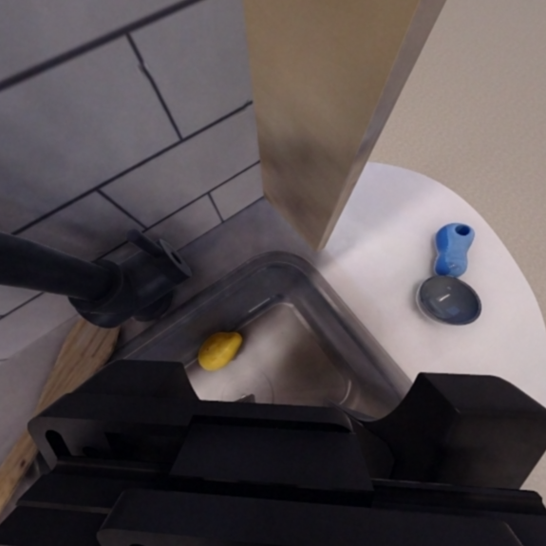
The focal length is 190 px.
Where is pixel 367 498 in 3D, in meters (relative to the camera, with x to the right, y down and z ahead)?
(0.013, 0.031, 0.023)

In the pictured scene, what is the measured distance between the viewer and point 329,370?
18.1cm

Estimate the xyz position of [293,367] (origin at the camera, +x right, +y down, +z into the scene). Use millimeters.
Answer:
(22, 97, 184)

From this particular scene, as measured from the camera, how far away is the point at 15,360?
0.143m

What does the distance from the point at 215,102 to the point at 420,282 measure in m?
0.179

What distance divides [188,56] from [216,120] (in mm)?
25

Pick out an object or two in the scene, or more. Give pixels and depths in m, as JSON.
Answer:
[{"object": "tap spout", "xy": [71, 277], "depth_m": 0.091}, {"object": "yellow toy food", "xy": [219, 356], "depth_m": 0.165}, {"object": "spoon", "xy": [431, 297], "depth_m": 0.141}, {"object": "faucet handle", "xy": [170, 261], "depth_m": 0.123}]

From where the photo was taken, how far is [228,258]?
0.162 m

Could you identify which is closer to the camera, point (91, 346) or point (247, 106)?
point (247, 106)

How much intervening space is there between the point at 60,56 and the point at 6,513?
0.248m

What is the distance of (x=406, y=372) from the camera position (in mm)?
127

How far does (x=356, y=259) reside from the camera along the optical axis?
15.6 centimetres

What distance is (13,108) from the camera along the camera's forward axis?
67 mm

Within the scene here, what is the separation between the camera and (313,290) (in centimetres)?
14.7

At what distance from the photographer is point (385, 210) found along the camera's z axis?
0.557 feet

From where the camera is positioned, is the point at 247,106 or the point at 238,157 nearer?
the point at 247,106

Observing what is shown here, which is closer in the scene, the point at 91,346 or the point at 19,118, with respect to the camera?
the point at 19,118
